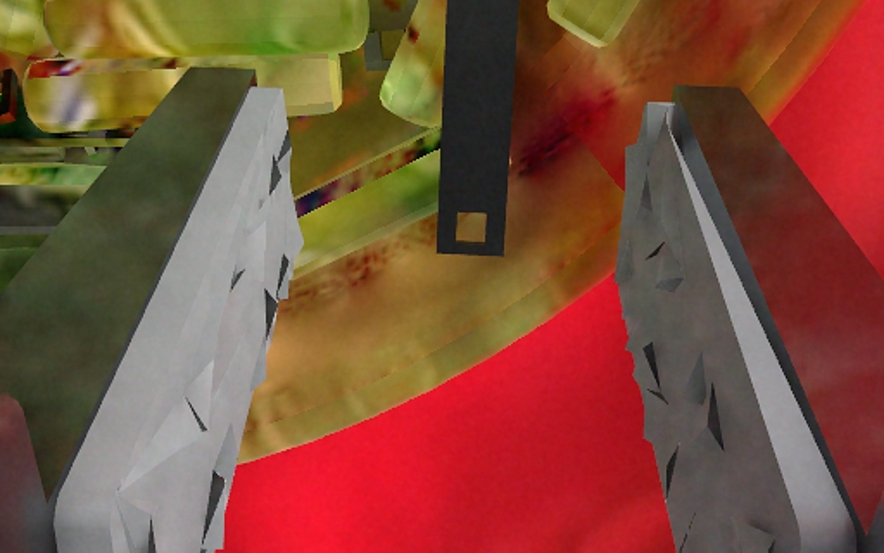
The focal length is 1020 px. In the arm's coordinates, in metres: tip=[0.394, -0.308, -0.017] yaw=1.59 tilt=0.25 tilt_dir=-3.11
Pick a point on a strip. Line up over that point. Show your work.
Strip: at (486, 30)
Going straight down, the gripper lands at: (461, 101)
Error right in the image ≈ 0.002 m
Error up in the image ≈ 0.008 m
Image right, in the arm's axes = (cos(yaw), sin(yaw)) = (cos(1.59), sin(1.59)) = (-0.019, 1.000)
Image up, in the arm's axes = (-sin(yaw), cos(yaw)) = (-1.000, -0.019)
Move = error right · image right + error up · image up = 0.002 · (-0.019, 1.000) + 0.008 · (-1.000, -0.019) = (-0.008, 0.002) m
New position = tip + move = (0.394, -0.308) + (-0.008, 0.002) = (0.386, -0.306) m
Distance to move = √((-0.008)² + 0.002²) = 0.008 m
Lined up to begin with (within 0.02 m)? 0.008 < 0.02, so yes
